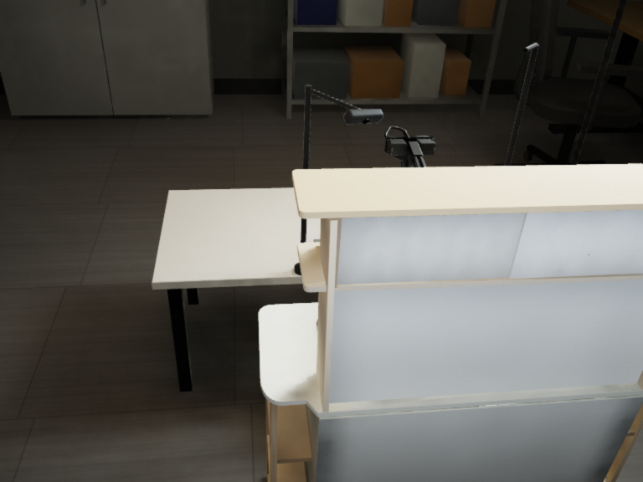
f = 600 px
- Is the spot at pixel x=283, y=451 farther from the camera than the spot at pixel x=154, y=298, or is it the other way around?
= spot at pixel x=154, y=298
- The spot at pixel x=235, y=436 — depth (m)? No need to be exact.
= 1.6
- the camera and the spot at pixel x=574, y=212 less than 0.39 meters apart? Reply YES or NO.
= NO
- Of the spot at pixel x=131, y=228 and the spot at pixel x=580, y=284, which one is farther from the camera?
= spot at pixel x=131, y=228
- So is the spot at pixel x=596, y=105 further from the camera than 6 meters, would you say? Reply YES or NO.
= NO
